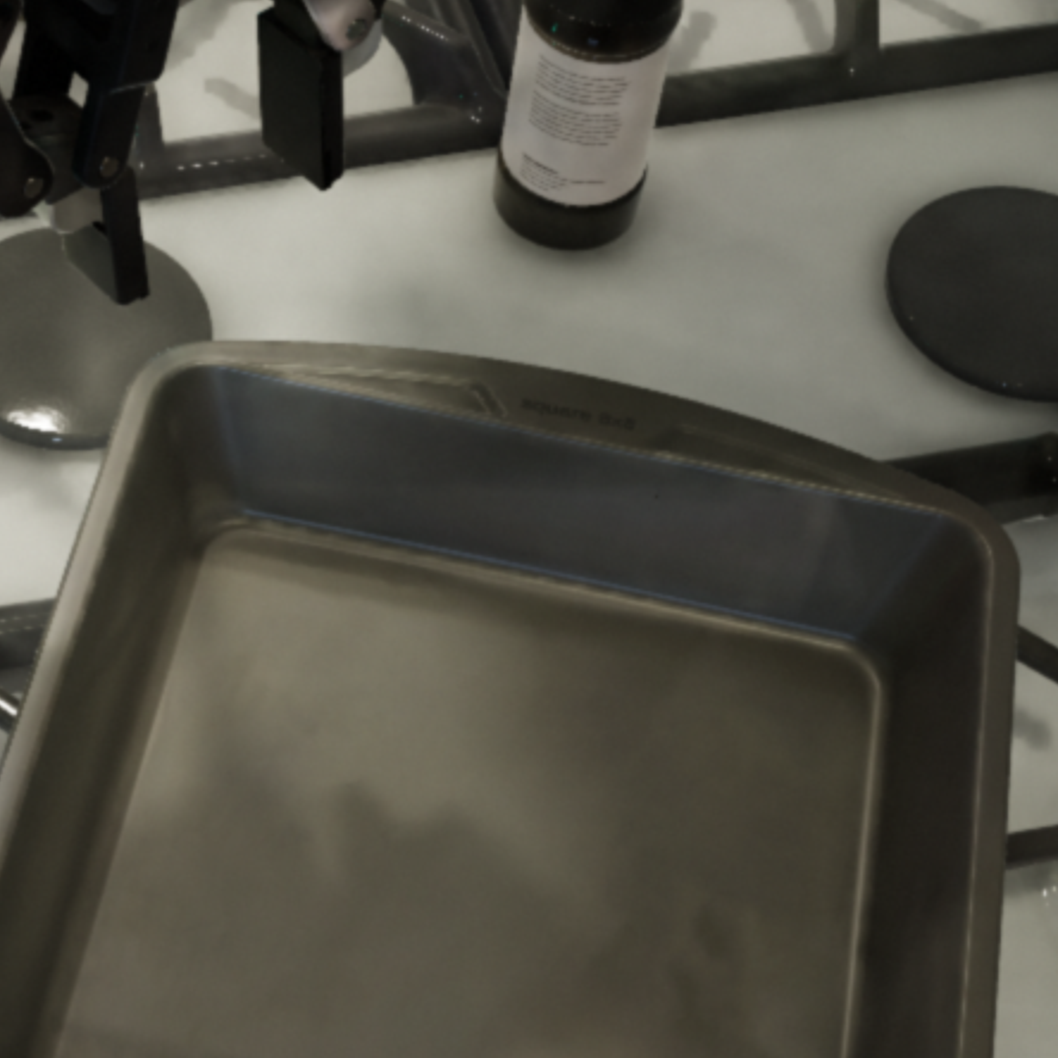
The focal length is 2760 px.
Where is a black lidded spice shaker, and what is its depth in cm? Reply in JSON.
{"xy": [592, 160], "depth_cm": 78.6}
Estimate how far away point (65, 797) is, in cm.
62.8
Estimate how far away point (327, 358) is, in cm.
68.8
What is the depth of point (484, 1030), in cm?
62.3
